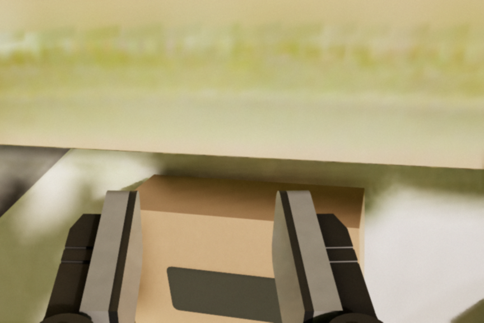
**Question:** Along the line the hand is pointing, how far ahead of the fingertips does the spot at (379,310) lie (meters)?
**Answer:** Approximately 0.181 m

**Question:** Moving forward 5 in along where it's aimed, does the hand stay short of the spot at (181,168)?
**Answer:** Yes

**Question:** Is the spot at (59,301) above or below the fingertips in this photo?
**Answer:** Below

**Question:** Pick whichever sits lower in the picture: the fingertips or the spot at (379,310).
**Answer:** The spot at (379,310)

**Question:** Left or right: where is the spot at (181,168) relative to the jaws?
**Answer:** Left

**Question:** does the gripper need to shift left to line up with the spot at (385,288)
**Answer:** No

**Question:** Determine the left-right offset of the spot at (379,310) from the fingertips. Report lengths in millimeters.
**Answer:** Right: 119 mm

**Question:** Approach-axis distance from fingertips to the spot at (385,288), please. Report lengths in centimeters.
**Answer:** Approximately 18.6 cm

